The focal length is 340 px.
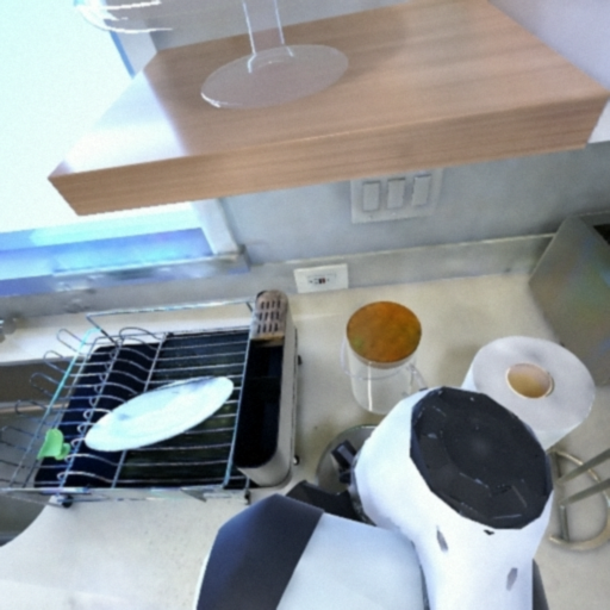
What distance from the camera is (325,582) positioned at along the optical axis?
16.4 centimetres

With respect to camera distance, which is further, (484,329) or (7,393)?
(7,393)

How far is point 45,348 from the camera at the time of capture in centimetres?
88.2

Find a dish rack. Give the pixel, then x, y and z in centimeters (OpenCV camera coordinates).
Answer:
(249, 440), at (-8.3, 20.4, 51.3)

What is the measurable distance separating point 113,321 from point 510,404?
2.988 feet

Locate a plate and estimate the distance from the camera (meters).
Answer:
[193, 408], 0.556 meters

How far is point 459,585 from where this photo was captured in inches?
5.92

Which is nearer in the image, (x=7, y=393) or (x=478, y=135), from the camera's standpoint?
(x=478, y=135)

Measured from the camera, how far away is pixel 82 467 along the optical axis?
2.017 feet

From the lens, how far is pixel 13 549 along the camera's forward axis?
0.595 meters

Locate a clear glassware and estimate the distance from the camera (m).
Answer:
[286,64], 0.315 m

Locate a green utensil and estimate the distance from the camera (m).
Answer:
(56, 443), 0.579 m

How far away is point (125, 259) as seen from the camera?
0.791 meters

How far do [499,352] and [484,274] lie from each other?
48.6 centimetres

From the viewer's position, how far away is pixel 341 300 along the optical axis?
2.730 feet

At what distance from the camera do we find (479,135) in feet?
0.812

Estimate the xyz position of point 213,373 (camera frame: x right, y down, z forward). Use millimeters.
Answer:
(-179, 135, 671)

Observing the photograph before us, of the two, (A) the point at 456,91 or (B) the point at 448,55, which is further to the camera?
(B) the point at 448,55

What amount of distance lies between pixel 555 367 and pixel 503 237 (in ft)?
1.494

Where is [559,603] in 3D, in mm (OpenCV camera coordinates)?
(338, 397, 453)

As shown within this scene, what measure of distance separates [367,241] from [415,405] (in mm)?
597
